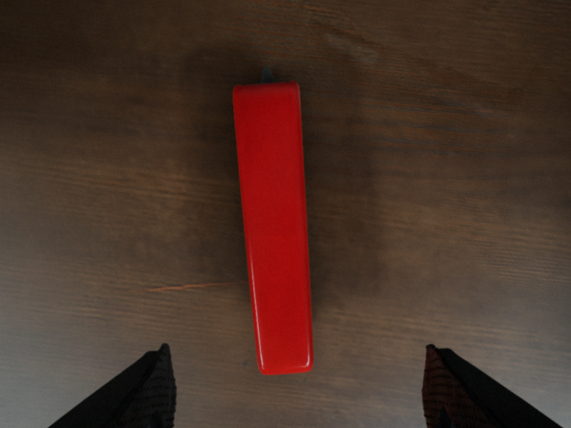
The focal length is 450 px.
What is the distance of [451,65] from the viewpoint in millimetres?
179

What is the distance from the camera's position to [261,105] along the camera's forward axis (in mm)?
151

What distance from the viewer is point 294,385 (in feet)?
0.641

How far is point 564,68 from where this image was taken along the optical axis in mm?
178

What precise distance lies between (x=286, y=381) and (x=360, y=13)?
0.514 feet

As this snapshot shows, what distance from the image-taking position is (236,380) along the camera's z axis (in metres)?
0.195

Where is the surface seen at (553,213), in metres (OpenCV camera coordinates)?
(0.113, 0.000, 0.186)

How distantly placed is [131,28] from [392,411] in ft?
0.638

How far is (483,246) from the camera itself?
0.615 feet

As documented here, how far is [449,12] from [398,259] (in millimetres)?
103

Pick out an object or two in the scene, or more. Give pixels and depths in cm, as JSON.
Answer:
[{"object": "red rectangular block", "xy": [262, 203], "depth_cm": 15.0}]

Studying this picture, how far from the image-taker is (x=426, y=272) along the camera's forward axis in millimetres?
189

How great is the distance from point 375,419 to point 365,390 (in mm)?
14

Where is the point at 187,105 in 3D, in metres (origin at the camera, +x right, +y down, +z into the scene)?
(-0.040, -0.044, 0.181)

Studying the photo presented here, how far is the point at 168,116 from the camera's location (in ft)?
0.597
